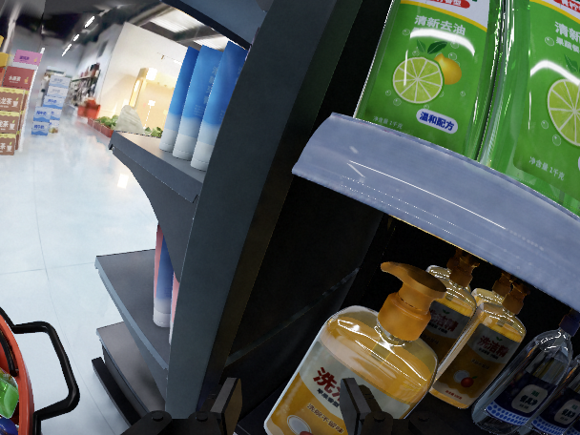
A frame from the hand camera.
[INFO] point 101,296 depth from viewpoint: 0.805m
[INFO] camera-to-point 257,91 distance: 0.149m
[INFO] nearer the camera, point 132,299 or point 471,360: point 471,360
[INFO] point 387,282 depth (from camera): 0.517m
